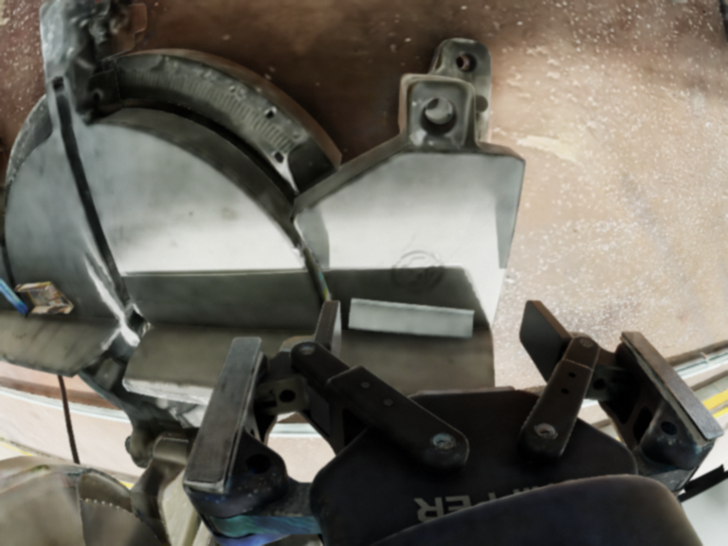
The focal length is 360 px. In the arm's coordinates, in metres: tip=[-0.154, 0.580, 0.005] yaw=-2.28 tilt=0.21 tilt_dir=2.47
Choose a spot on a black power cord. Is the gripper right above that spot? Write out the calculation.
Black power cord: at (64, 395)
Spot straight below the gripper: (428, 292)
Gap right in the picture ≈ -0.388 m
Gap up in the picture ≈ -0.179 m
Picture right, in the arm's axes = (cos(yaw), sin(yaw)) = (cos(-2.28), sin(-2.28)) = (-0.651, -0.759)
Picture up, in the arm's axes = (-sin(yaw), cos(yaw)) = (0.759, -0.651)
Move = gap right × picture right + gap up × picture up = -0.388 × (-0.651, -0.759) + (-0.179) × (0.759, -0.651) = (0.117, 0.411) m
Target = tip + move = (-0.154, 0.580) + (0.117, 0.411) = (-0.037, 0.991) m
Distance to move = √(0.117² + 0.411²) = 0.427 m
Lined up (within 0.02 m)? 0.427 ≥ 0.02, so no
